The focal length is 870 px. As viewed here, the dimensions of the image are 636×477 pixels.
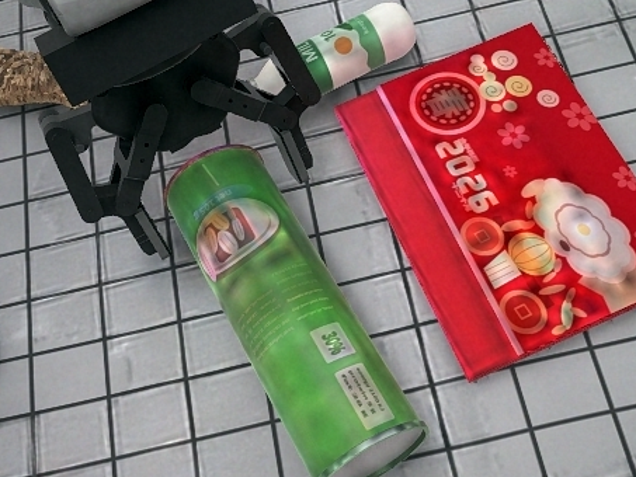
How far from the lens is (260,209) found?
0.494 m

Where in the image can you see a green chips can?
[292, 293]

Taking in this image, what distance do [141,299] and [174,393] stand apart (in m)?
0.067

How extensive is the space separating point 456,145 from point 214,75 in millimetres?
173

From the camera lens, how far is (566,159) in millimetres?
542

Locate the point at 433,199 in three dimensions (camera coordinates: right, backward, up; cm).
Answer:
(7.2, -54.4, 2.4)

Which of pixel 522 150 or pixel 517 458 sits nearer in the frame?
pixel 517 458

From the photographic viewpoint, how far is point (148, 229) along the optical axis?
19.45 inches

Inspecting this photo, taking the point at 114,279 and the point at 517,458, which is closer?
the point at 517,458

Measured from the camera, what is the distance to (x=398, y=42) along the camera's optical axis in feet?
1.906

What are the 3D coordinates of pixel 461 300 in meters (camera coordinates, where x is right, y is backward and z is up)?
(0.084, -0.511, -0.037)

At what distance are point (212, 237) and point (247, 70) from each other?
0.574ft

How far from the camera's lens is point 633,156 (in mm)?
549

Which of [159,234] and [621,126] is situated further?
[621,126]

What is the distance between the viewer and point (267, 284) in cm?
46.9

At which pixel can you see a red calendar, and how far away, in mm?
[458,184], 544 mm

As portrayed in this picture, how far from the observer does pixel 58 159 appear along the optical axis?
45.3 cm

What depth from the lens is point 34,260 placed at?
1.875 ft

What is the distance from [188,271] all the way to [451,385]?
0.179 metres
